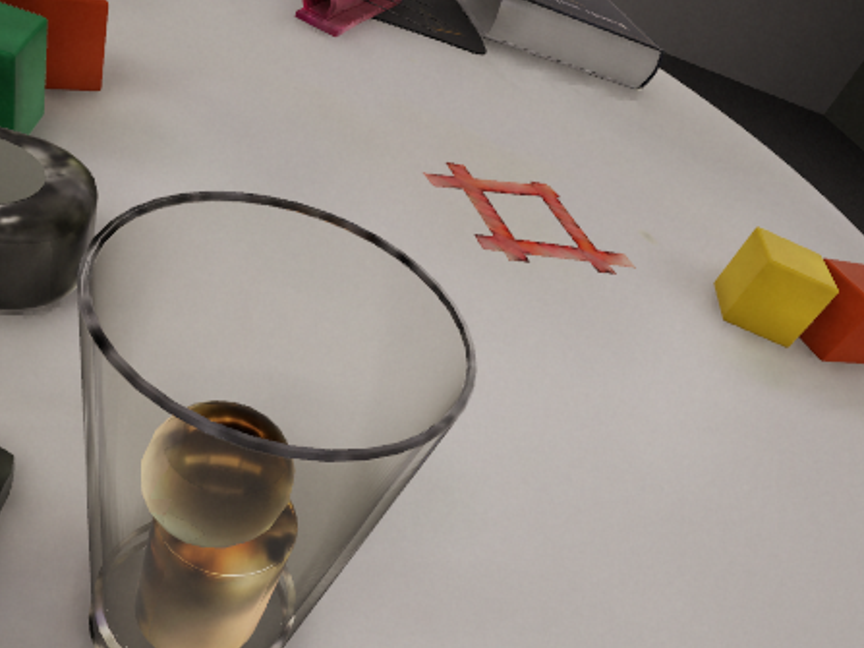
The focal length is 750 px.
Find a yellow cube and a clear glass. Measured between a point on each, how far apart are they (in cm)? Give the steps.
Yellow cube: pixel (768, 302), depth ≈ 47.9 cm
Clear glass: pixel (211, 501), depth ≈ 13.0 cm
Offset across the image ≈ 27.0 cm
Depth offset = 47.9 − 13.0 = 34.9 cm
Total distance = √(offset across the image² + depth offset²) = √(27.0² + 34.9²) = 44.1 cm
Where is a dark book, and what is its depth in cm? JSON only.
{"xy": [538, 20], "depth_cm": 76.2}
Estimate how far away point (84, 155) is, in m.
0.37
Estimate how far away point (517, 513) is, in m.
0.30
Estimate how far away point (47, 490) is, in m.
0.23
